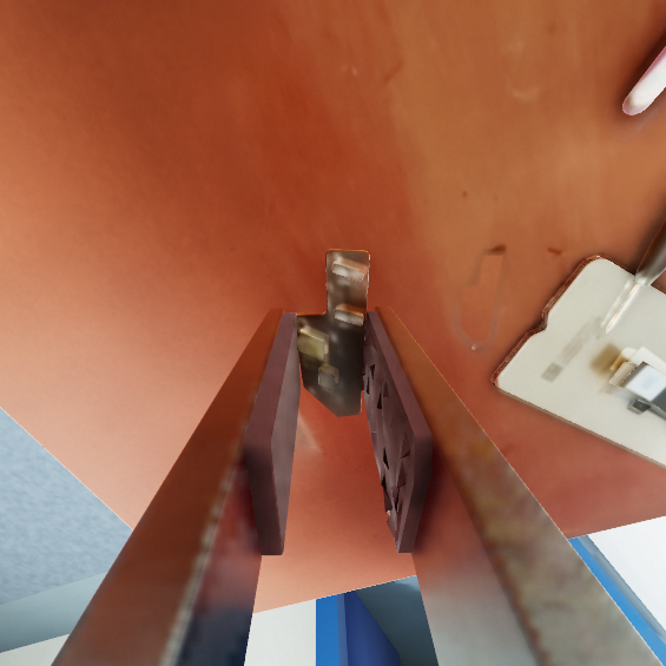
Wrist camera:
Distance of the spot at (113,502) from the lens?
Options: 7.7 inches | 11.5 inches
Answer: 7.7 inches
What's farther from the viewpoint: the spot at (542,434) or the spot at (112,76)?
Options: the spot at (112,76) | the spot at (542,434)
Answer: the spot at (542,434)
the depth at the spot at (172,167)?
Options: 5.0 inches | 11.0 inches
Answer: 5.0 inches
